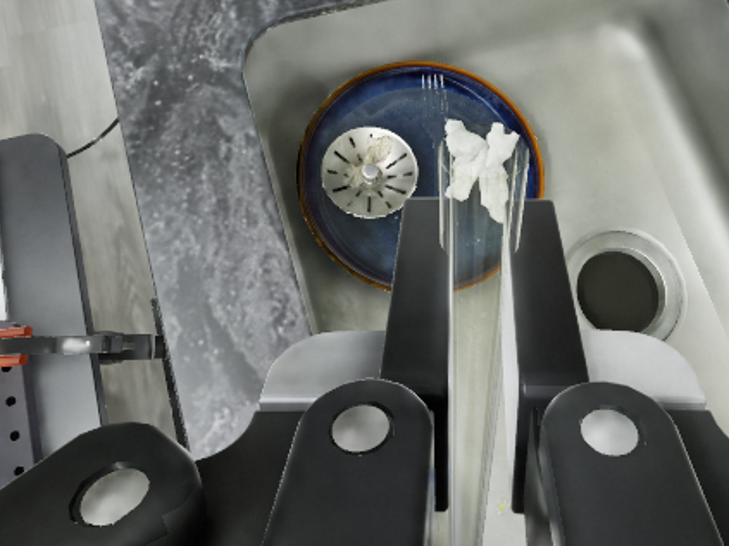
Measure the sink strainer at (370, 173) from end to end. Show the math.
Actual size ≈ 8.3 cm
Edges: (320, 173), (418, 173)
Size in the image = 418 − 320 = 98 px
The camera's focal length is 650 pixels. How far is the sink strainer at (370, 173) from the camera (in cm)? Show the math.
Distance from the camera = focal length × actual size ÷ size in the image = 650 × 8.3 ÷ 98 = 55.1 cm
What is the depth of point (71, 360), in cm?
50.9
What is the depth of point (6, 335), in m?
0.484
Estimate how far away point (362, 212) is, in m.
0.551
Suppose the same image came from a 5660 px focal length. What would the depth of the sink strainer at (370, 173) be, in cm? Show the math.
Distance from the camera = focal length × actual size ÷ size in the image = 5660 × 8.3 ÷ 98 = 479.4 cm
